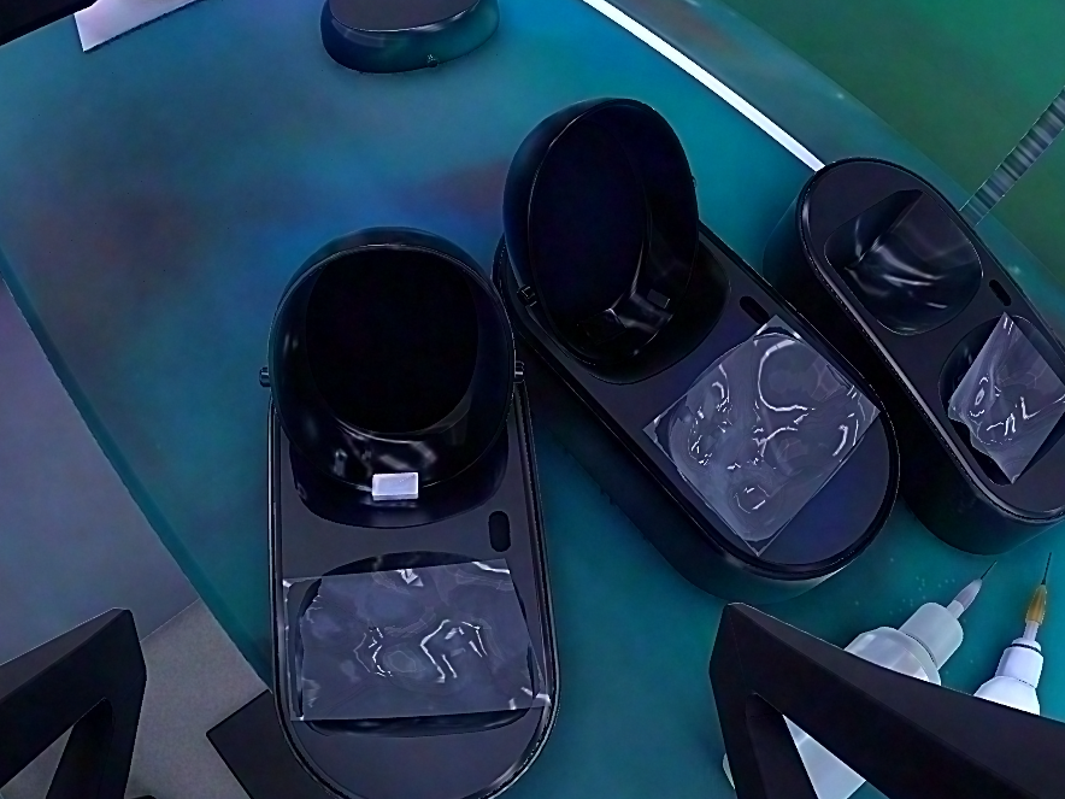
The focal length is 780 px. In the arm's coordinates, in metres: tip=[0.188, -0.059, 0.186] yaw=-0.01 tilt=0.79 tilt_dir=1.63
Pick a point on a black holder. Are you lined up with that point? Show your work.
Black holder: at (416, 650)
Where the gripper would land if lowered vertically: (455, 677)
Offset right in the image ≈ -0.012 m
Offset up in the image ≈ 0.010 m
Image right, in the arm's axes = (cos(yaw), sin(yaw)) = (cos(-0.01), sin(-0.01)) = (1.000, -0.010)
Image up, in the arm's axes = (-sin(yaw), cos(yaw)) = (0.010, 1.000)
Move = offset right × image right + offset up × image up = -0.012 × (1.000, -0.010) + 0.010 × (0.010, 1.000) = (-0.012, 0.010) m
Goal = tip + move = (0.188, -0.059) + (-0.012, 0.010) = (0.176, -0.049) m
Distance to move = √((-0.012)² + 0.010²) = 0.016 m
Lined up (within 0.02 m)? 0.016 < 0.02, so yes
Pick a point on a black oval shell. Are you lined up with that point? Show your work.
Black oval shell: at (349, 391)
Where the gripper would land if lowered vertically: (455, 677)
Offset right in the image ≈ -0.034 m
Offset up in the image ≈ 0.097 m
Image right, in the arm's axes = (cos(yaw), sin(yaw)) = (cos(-0.01), sin(-0.01)) = (1.000, -0.010)
Image up, in the arm's axes = (-sin(yaw), cos(yaw)) = (0.010, 1.000)
Move = offset right × image right + offset up × image up = -0.034 × (1.000, -0.010) + 0.097 × (0.010, 1.000) = (-0.033, 0.097) m
Goal = tip + move = (0.188, -0.059) + (-0.033, 0.097) = (0.155, 0.038) m
Distance to move = √((-0.033)² + 0.097²) = 0.102 m
Lined up (within 0.02 m)? 0.102 ≥ 0.02, so no
